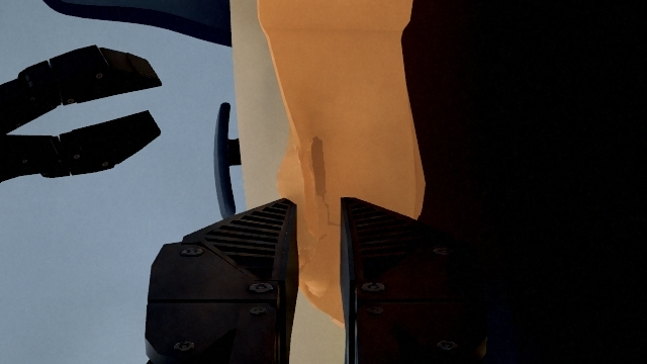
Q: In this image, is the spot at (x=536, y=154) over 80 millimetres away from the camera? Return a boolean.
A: true
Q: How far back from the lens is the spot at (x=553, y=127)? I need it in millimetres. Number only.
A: 173
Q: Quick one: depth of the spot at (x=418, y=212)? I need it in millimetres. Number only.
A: 212
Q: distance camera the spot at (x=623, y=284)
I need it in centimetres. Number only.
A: 15.2
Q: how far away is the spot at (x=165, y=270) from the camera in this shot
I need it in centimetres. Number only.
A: 13.9
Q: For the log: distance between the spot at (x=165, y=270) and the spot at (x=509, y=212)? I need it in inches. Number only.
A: 4.2
